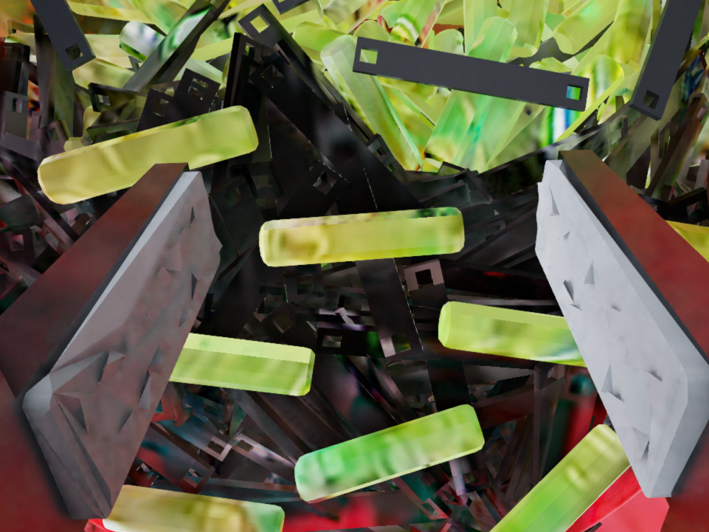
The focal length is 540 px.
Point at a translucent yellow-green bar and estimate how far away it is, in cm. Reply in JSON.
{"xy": [416, 224], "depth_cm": 10.0}
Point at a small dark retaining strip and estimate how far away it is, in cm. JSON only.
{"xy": [678, 15], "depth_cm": 12.4}
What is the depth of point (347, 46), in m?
0.12
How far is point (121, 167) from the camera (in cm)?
9.6
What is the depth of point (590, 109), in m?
0.13
